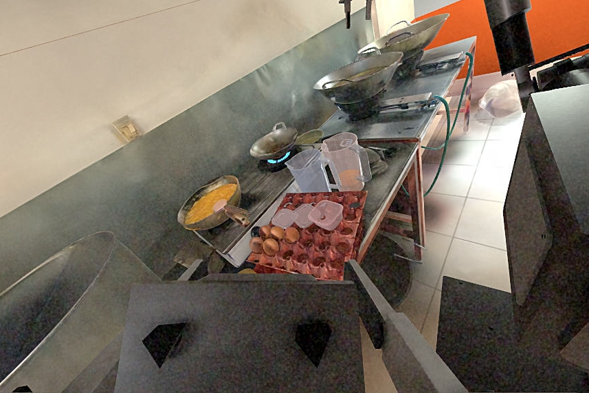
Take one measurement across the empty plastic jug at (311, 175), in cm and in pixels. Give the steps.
True size ≈ 15.6 cm
Endpoints: (297, 184), (333, 162)
Size in the image = √((333 − 297)² + (184 − 162)²) = 42 px
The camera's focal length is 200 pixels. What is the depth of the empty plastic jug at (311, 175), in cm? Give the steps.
Depth = focal length × true size / size in the image = 200 × 15.6 / 42 = 74.3 cm
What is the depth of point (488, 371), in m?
0.647
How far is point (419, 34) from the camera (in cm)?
129.3
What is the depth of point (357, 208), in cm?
56.2
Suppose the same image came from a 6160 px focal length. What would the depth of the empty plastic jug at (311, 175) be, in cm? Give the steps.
Depth = focal length × true size / size in the image = 6160 × 15.6 / 42 = 2288.0 cm
